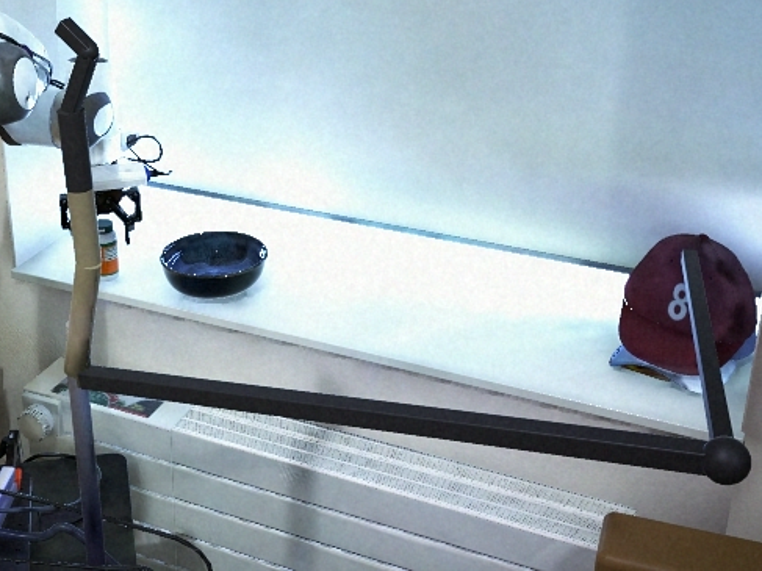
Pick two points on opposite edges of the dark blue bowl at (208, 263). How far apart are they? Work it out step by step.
True span ≈ 17.7 cm
Edges: (161, 264), (264, 264)
Span in the image = 264 - 161 = 103 px
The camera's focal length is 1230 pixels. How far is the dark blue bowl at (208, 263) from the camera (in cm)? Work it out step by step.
Depth = focal length * true span / span in the image = 1230 * 17.7 / 103 = 211.4 cm
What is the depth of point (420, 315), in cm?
204.6
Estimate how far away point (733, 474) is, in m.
0.893
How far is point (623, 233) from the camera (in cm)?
204.5
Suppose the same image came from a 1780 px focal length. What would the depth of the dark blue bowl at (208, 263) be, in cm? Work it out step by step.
Depth = focal length * true span / span in the image = 1780 * 17.7 / 103 = 305.9 cm
